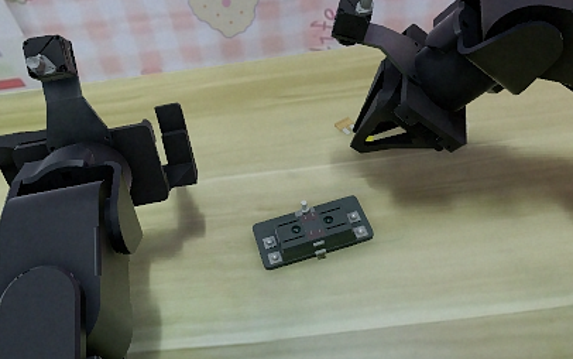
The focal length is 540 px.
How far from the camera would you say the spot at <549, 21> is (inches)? Maybe 13.8 inches.
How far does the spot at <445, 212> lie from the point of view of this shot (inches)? 18.8 inches.
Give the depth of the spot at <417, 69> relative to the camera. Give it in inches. The depth is 16.6 inches.
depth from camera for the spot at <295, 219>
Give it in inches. Estimated at 18.3 inches.
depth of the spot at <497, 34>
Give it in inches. Estimated at 14.4 inches.
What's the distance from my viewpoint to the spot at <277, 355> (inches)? The spot at <277, 355> sits about 16.1 inches away.
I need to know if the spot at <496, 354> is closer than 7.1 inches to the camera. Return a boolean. false
